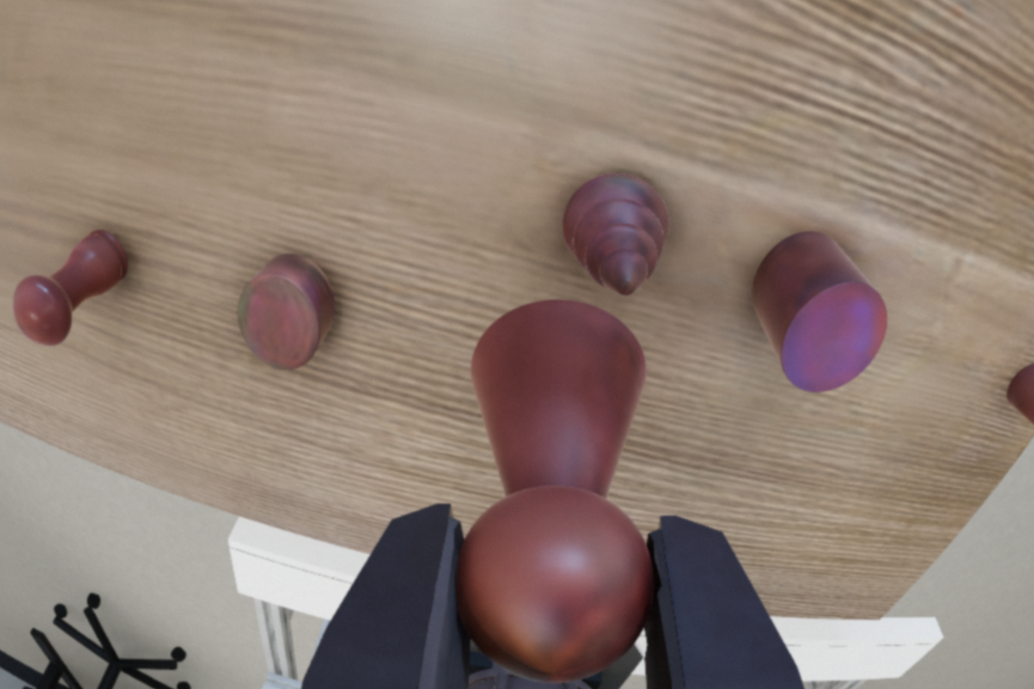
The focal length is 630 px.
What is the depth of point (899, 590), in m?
0.323
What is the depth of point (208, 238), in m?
0.214
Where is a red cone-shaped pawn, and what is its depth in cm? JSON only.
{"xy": [531, 605], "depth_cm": 7.8}
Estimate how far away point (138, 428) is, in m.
0.263
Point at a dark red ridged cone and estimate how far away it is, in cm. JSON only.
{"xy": [603, 229], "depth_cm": 17.9}
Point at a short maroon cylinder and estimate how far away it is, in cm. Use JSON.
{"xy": [275, 303], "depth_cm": 20.7}
